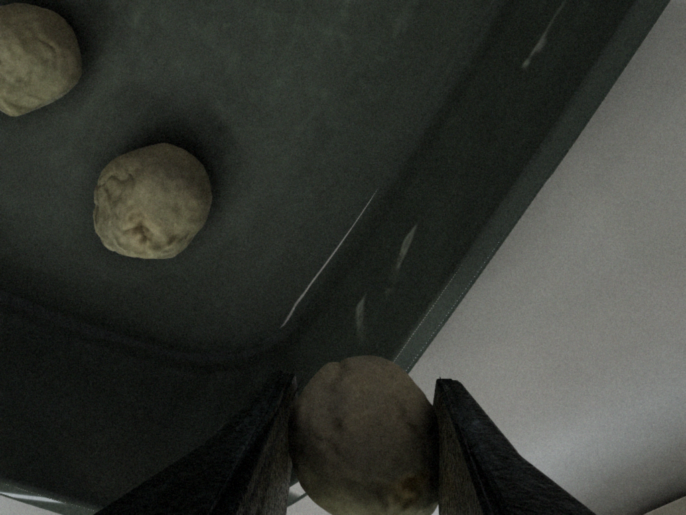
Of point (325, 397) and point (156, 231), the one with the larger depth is point (156, 231).
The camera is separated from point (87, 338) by 26.6 cm.
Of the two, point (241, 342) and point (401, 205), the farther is point (241, 342).
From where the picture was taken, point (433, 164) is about 22.2 cm away.
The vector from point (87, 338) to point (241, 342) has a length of 5.1 cm.
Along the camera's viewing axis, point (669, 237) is 24.9 cm out.
